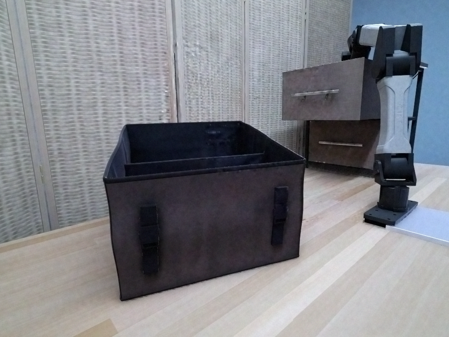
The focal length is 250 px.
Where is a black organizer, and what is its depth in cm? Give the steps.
Pixel: (216, 218)
Edge pixels: (109, 214), (303, 189)
Size in pixels = sqrt((303 - 109)^2 + (214 - 189)^2) = 196 px
Actual size: about 31.7 cm
Depth = focal length * actual size / size in pixels = 250 * 31.7 / 196 = 40.4 cm
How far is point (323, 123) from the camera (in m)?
1.193
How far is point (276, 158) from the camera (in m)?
0.538
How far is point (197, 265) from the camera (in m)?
0.411
